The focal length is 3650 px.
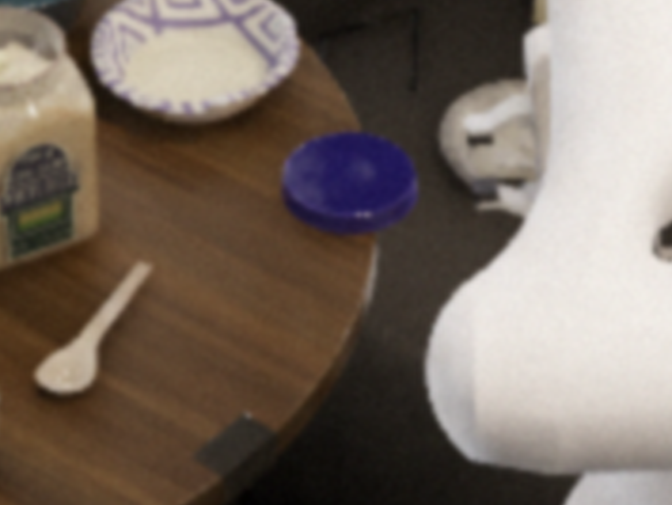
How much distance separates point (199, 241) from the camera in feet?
8.268

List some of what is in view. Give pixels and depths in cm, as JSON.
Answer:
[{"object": "purple lid", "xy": [370, 199], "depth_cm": 253.0}]

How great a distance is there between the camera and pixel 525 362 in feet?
6.137

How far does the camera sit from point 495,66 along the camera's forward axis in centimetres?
369.5

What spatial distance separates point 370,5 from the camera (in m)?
3.768

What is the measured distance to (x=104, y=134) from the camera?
2.607 m

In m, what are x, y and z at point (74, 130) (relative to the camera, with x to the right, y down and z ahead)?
(-0.176, -0.082, 2.445)

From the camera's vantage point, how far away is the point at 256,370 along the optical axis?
242.3 centimetres

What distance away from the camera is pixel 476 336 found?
1.878 meters

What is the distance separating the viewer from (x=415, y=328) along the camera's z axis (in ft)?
11.203
